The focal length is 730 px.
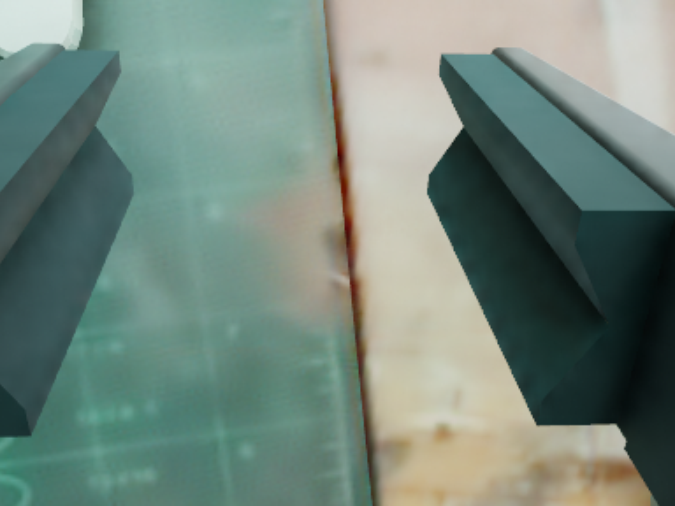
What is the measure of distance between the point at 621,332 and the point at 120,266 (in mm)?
107

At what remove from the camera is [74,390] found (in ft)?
0.488

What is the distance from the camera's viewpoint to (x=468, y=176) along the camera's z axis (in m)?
0.099

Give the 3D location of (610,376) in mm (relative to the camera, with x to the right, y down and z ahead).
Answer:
(24, 11, 64)

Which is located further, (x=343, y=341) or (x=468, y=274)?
(x=343, y=341)

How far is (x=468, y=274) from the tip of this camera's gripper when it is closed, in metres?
0.038

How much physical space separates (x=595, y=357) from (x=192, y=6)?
0.107 meters

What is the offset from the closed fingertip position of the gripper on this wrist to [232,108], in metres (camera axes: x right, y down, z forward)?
(-0.012, -0.009, 0.035)

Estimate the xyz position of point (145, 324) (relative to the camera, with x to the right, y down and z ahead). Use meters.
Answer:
(-0.040, 0.015, 0.148)

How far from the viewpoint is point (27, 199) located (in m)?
0.062

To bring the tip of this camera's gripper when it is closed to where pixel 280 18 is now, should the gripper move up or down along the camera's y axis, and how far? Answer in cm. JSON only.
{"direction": "up", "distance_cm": 2.6}

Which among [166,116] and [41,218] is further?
[166,116]

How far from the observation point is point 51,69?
90 mm

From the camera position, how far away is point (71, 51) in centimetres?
9.8

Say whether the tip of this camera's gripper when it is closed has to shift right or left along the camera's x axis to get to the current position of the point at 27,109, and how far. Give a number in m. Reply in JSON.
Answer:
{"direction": "left", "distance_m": 0.024}

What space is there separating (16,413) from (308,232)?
92 millimetres

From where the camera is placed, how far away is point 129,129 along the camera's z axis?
14.1 centimetres

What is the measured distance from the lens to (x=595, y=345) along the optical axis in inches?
2.47

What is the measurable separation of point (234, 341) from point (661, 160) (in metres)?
0.104

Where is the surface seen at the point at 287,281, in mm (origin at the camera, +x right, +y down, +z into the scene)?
(-10, 6, 150)

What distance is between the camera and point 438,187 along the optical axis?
0.350ft

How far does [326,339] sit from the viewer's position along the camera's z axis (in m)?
0.154

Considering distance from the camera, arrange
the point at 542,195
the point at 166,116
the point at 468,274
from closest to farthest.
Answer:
the point at 542,195 → the point at 468,274 → the point at 166,116

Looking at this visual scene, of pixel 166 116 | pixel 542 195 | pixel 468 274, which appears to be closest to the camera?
pixel 542 195

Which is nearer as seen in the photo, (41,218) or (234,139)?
(41,218)
